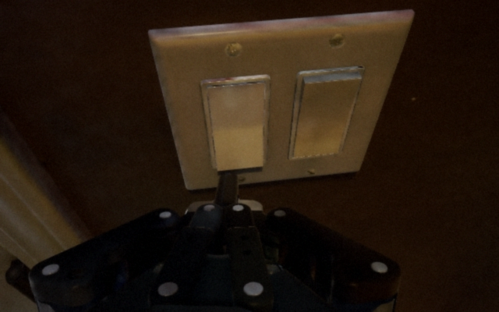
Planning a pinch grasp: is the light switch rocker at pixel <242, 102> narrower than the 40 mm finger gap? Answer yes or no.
yes
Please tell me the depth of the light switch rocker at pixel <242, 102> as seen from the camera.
185 mm
